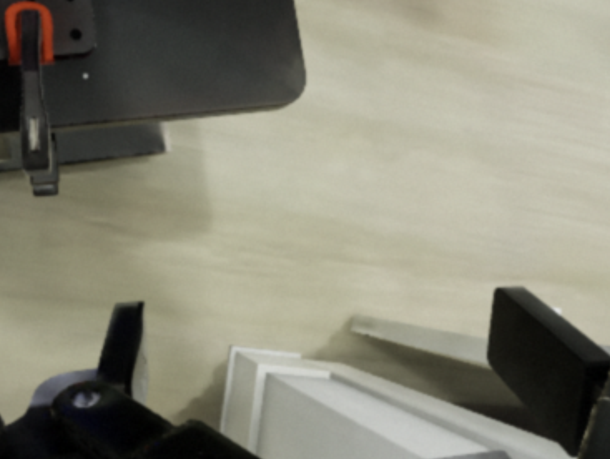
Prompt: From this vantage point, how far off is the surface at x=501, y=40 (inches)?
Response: Looks like 57.8 in.

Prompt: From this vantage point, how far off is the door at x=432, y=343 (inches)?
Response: Looks like 40.4 in.

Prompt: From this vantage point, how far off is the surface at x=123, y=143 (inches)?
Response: Looks like 40.6 in.

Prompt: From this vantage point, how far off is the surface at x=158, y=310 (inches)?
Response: Looks like 45.1 in.

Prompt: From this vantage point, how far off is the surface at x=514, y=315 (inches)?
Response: Looks like 6.1 in.

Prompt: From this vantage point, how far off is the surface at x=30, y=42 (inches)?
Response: Looks like 14.2 in.

